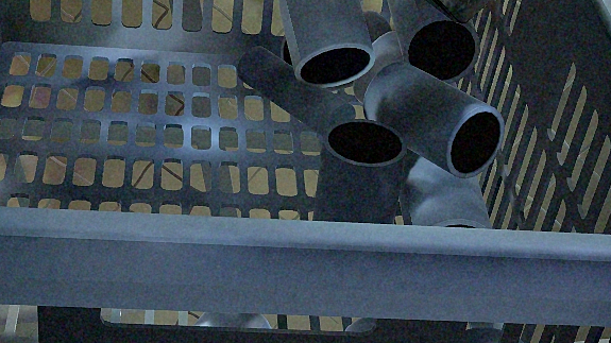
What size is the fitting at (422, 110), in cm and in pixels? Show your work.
True size ~ 7.4 cm
Edges: (370, 80), (496, 154)
Size in the image = sqrt((496 - 370)**2 + (154 - 80)**2) = 146 px
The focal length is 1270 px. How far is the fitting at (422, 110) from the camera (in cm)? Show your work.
Distance from the camera = focal length * true size / size in the image = 1270 * 7.4 / 146 = 64.4 cm
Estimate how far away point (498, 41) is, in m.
0.646
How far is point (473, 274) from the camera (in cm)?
37.2
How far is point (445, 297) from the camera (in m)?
0.388
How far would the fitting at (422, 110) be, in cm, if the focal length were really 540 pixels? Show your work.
Distance from the camera = focal length * true size / size in the image = 540 * 7.4 / 146 = 27.4 cm
